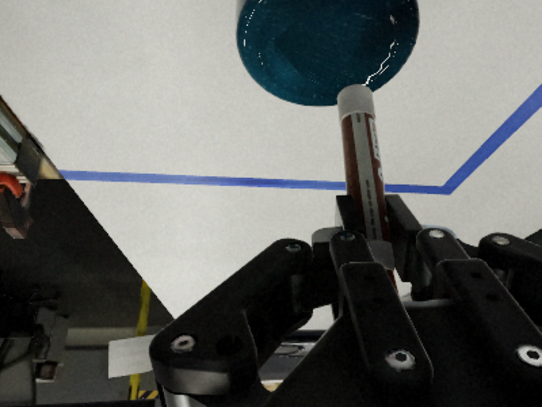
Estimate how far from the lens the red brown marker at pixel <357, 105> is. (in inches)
7.1 inches from the camera.
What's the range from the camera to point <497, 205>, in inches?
Looks like 22.8 inches.
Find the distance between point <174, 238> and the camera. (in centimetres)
I'd estimate 68.4 centimetres.
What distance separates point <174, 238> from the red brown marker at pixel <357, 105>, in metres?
0.555 metres
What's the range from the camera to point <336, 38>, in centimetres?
19.8 centimetres, roughly.
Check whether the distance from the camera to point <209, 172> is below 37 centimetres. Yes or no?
No.
